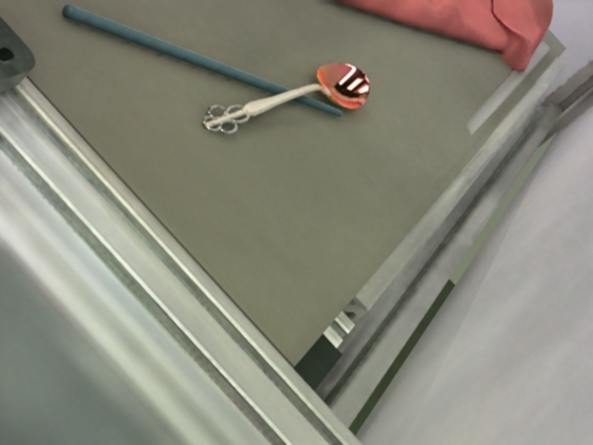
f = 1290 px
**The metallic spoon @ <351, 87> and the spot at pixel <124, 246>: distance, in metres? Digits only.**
0.279

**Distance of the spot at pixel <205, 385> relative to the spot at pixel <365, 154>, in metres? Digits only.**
0.271

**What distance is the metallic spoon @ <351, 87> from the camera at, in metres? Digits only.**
0.760

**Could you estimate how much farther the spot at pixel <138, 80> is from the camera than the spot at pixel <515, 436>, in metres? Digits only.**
0.174

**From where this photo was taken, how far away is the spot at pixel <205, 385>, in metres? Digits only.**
0.492

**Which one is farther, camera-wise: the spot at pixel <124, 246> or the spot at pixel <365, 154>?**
spot at pixel <365, 154>

